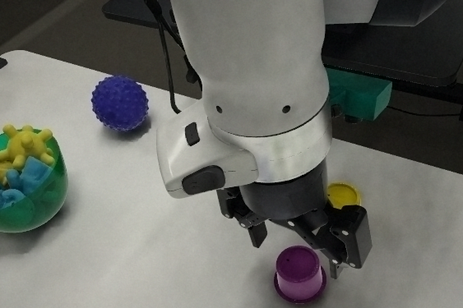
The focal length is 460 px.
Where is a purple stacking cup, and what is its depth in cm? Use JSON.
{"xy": [289, 281], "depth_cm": 48.5}
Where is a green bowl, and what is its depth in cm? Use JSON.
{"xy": [13, 219], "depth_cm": 57.7}
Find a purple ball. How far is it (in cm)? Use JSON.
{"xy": [120, 113], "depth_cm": 69.4}
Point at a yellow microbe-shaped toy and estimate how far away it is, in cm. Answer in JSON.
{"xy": [36, 143], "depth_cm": 61.2}
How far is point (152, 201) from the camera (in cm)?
64.3
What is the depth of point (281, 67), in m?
0.255
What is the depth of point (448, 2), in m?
0.672
